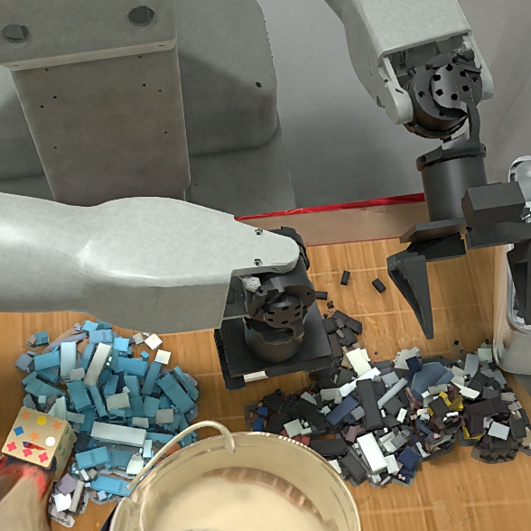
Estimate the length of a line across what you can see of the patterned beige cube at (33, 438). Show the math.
Actual span: about 7.2 cm
Opposite edges: (11, 428), (69, 455)
Span in pixels = sqrt((69 - 11)^2 + (455 - 428)^2) = 64 px
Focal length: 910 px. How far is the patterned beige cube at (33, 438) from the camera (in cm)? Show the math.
Depth = focal length * actual span / span in pixels = 910 * 7.2 / 64 = 102.4 cm
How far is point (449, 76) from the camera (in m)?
0.803
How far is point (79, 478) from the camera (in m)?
1.000
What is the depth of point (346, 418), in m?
0.982
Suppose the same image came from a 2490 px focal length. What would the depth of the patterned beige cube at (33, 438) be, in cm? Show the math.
Depth = focal length * actual span / span in pixels = 2490 * 7.2 / 64 = 280.1 cm
